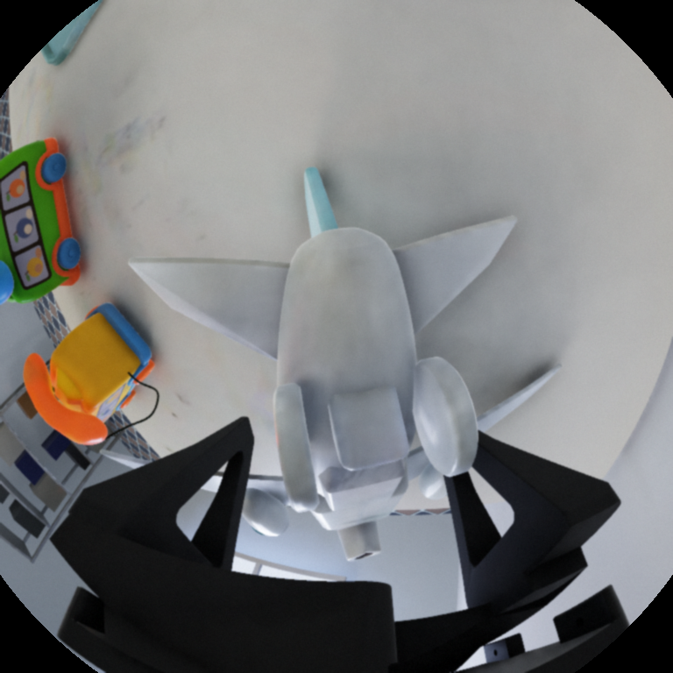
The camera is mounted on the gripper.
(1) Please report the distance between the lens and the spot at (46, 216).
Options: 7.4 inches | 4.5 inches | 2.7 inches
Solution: 4.5 inches
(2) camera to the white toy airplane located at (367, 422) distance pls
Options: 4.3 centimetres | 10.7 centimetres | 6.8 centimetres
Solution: 6.8 centimetres
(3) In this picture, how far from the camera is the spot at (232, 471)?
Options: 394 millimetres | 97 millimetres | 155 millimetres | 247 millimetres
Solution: 97 millimetres
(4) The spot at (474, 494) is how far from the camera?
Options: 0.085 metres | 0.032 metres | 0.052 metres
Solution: 0.085 metres
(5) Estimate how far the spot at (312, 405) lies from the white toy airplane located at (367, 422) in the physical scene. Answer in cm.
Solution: 1.5 centimetres
